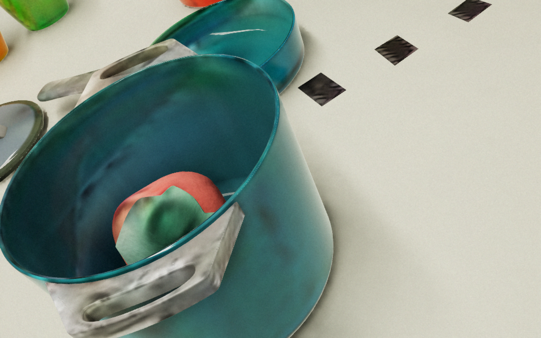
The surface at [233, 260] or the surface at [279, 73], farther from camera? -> The surface at [279, 73], I'd say.
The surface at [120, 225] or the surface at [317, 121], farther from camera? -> The surface at [317, 121], I'd say.
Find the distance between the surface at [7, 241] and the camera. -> Estimated at 8 in.
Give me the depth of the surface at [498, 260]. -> About 8 in from the camera.
